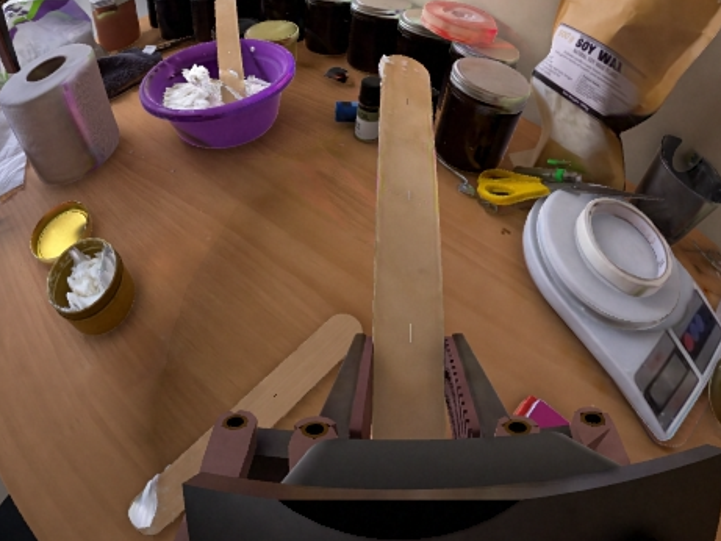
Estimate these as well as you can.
1. how far between the white kitchen scale @ (626, 341) and the point at (676, 377)
I need it in centimetres.
Approx. 6.1 cm
2. What distance separates the point at (280, 472) from the brown wax bag @ (595, 66), in centimetres?
Approx. 35.8 cm
3. Is the wooden spatula @ (404, 271) nearer than 20 cm to the camera or not?
Yes
4. Tell me the distance from the viewpoint to the white kitchen scale @ (626, 341). I need it in centimetres.
Approx. 25.1 cm
5. How far back from the lens is the point at (377, 394), in centimetres?
Approx. 13.0 cm
6. So how far is the point at (601, 72) from the wooden spatula @ (404, 271), in centimetres?
Approx. 27.5 cm
